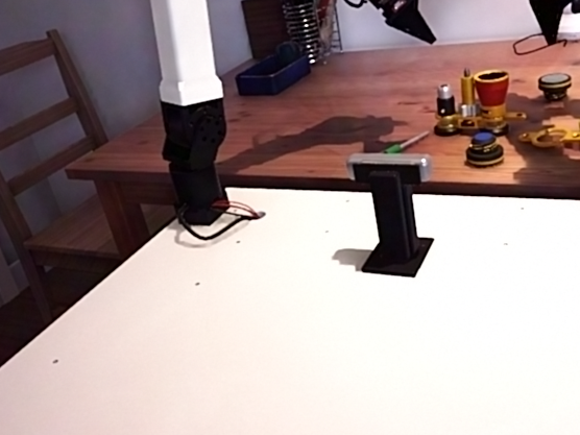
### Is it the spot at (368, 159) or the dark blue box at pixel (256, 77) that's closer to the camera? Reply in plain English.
Measured from the camera, the closer of the spot at (368, 159) and the dark blue box at pixel (256, 77) is the spot at (368, 159).

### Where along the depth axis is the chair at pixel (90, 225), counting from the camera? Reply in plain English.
The range from the camera to the chair at pixel (90, 225) is 1732 mm.

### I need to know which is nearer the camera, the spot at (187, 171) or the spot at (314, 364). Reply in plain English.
Of the spot at (187, 171) and the spot at (314, 364), the camera is closer to the spot at (314, 364).

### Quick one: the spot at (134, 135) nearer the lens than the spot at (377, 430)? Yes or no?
No

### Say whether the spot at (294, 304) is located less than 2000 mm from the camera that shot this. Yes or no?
Yes

